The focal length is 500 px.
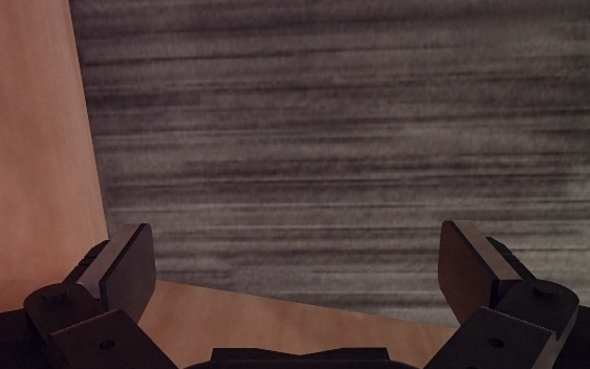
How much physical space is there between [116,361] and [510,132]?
45.6 centimetres

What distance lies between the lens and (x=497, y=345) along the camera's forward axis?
0.265 ft

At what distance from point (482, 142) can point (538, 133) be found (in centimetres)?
5.0

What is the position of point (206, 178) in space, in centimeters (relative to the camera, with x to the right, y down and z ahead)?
(-8.7, -0.6, 49.0)

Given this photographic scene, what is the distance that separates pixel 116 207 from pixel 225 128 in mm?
143

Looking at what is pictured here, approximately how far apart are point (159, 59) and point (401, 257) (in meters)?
0.31

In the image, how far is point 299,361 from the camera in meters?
0.09

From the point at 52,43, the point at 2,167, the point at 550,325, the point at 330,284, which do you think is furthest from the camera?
the point at 330,284

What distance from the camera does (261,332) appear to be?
42.7 cm

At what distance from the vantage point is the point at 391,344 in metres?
0.44

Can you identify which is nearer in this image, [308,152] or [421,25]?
[421,25]

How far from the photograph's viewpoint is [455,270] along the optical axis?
0.443 ft

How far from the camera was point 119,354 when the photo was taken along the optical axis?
0.08 m

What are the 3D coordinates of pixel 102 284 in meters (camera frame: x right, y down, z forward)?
(-0.043, 0.022, 0.110)

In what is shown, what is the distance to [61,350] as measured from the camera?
0.256 ft

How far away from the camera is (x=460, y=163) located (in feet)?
1.56

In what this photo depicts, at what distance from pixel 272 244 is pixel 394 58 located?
0.22 m

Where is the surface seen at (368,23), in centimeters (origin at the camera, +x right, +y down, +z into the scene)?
(6.4, -14.1, 43.5)

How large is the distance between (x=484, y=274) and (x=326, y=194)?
1.235 ft

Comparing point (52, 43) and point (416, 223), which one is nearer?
point (52, 43)

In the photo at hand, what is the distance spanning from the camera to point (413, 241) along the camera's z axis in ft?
1.66

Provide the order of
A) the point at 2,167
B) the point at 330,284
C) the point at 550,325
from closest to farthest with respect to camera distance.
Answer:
the point at 550,325
the point at 2,167
the point at 330,284

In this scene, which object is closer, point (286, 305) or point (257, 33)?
point (257, 33)
